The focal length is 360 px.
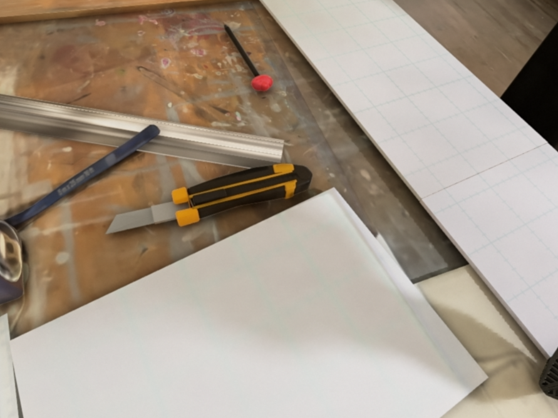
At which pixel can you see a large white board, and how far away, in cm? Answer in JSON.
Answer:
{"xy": [382, 47], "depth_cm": 49.4}

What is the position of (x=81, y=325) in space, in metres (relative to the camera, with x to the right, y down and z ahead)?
(-0.149, 0.087, 0.277)

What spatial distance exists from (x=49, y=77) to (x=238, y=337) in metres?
0.376

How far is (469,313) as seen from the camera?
0.309 m

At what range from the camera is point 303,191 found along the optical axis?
0.365 metres

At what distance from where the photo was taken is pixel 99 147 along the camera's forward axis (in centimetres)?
38.3

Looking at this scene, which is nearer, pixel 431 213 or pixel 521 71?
pixel 431 213

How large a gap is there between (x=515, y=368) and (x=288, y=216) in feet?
0.744

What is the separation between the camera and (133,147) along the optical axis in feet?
1.230

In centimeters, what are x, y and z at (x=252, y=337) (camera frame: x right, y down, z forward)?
(-2.0, 10.0, 28.1)

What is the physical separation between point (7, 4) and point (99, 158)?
0.961 feet

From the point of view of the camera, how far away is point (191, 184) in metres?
0.367

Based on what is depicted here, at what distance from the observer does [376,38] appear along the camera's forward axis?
504mm

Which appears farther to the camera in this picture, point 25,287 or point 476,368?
point 25,287

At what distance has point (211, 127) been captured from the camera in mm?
409

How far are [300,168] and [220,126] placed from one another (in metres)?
0.114

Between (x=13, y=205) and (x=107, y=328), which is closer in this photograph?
(x=107, y=328)

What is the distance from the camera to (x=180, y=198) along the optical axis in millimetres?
336

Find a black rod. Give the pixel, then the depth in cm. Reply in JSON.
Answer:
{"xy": [258, 82], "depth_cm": 43.6}
